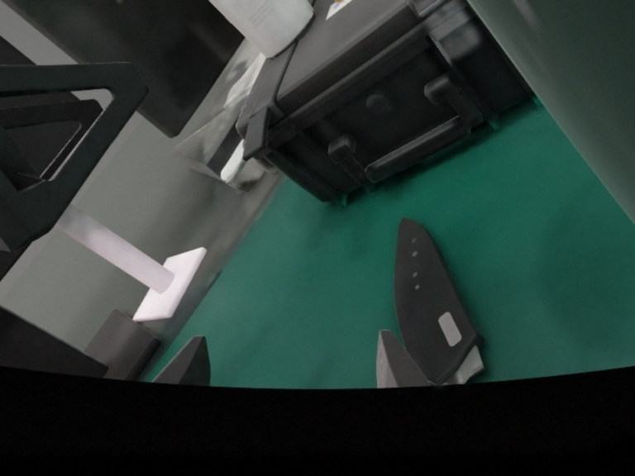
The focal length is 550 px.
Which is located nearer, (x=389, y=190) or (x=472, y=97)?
(x=472, y=97)

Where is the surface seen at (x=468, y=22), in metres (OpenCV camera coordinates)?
(0.099, -0.142, 0.364)

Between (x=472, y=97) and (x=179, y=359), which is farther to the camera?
(x=472, y=97)

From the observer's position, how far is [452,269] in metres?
0.369

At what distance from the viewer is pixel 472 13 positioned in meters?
0.354

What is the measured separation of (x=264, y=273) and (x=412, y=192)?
180 mm

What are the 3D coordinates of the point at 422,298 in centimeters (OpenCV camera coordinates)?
(6.9, 4.0, 36.0)

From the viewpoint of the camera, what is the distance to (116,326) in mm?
739

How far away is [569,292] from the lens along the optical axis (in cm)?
29.6

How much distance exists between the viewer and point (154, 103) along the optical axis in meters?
0.732

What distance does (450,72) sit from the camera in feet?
1.265

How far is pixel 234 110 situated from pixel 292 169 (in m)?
0.374

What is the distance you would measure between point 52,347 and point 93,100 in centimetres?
41.2

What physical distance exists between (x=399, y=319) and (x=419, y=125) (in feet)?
0.540

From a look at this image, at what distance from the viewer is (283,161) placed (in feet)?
1.623

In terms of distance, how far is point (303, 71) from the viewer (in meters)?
0.441

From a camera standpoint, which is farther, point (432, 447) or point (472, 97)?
point (472, 97)

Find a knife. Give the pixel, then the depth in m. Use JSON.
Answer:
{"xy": [427, 283], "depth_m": 0.366}
